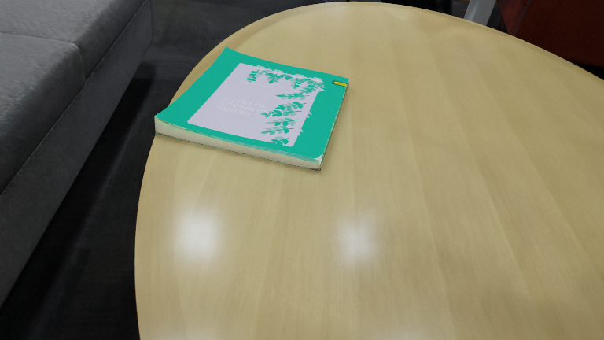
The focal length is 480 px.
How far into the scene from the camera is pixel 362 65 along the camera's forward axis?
2.565 ft

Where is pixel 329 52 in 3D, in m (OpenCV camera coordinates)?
(0.047, -0.199, 0.812)

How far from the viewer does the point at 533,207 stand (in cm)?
51.6

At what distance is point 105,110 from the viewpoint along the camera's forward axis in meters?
1.215

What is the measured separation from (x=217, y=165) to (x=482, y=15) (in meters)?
1.313

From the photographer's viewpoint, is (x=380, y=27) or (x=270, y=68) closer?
(x=270, y=68)

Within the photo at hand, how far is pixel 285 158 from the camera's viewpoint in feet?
1.704

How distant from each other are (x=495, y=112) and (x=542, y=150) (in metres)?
0.103

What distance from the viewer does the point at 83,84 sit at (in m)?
1.010

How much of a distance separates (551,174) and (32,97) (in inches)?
30.93

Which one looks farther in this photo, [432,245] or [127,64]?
[127,64]

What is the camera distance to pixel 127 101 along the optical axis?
1648mm

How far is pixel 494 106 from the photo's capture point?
718mm

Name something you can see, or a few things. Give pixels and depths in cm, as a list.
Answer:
- green book [211, 116]: 55.7 cm

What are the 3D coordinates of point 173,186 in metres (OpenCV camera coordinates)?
(-0.125, 0.016, 0.465)

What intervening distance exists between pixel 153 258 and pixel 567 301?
13.74 inches

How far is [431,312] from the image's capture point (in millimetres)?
379

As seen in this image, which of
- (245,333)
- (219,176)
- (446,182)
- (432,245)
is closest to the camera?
(245,333)
